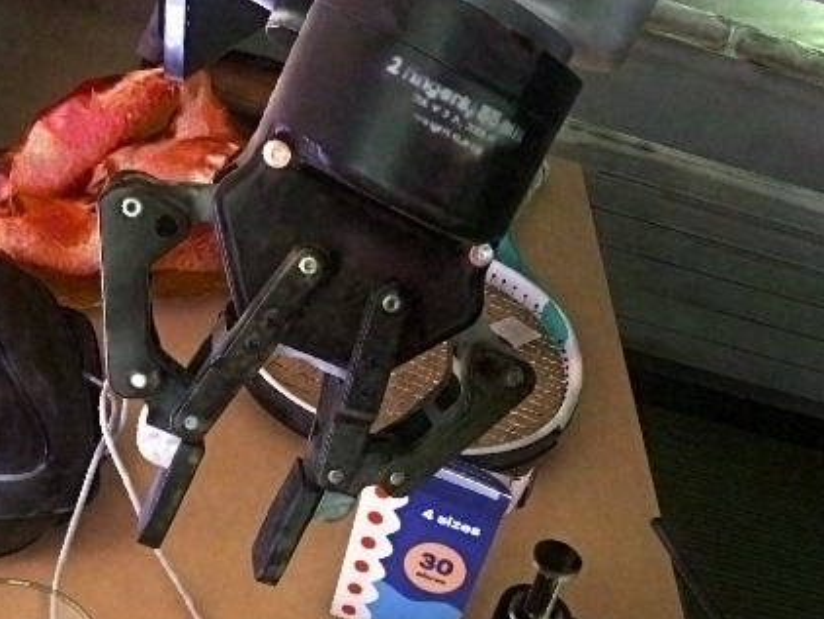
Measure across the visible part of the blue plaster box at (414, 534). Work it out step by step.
Actual span ~ 6.8 cm
Edge pixels: (357, 515), (486, 558)
Span in the image = sqrt((486 - 357)**2 + (558 - 515)**2) = 136 px
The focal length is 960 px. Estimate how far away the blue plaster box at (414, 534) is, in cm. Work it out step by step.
Distance = focal length * actual span / span in the image = 960 * 6.8 / 136 = 48.0 cm
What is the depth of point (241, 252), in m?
0.26
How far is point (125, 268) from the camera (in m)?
0.25
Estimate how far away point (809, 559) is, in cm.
207.4
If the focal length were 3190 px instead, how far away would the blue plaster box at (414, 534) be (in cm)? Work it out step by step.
Distance = focal length * actual span / span in the image = 3190 * 6.8 / 136 = 159.5 cm
